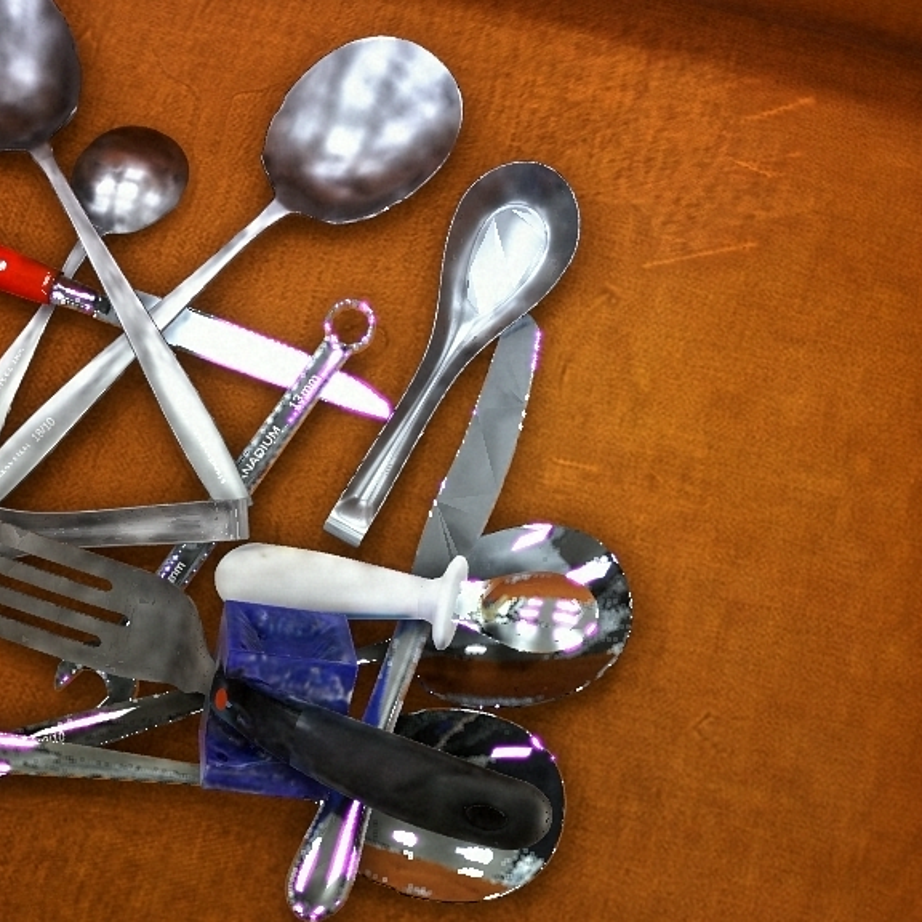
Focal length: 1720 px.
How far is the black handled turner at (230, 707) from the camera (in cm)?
54.6
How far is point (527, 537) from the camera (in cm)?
59.2
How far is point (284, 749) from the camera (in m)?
0.526
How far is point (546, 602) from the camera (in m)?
0.554
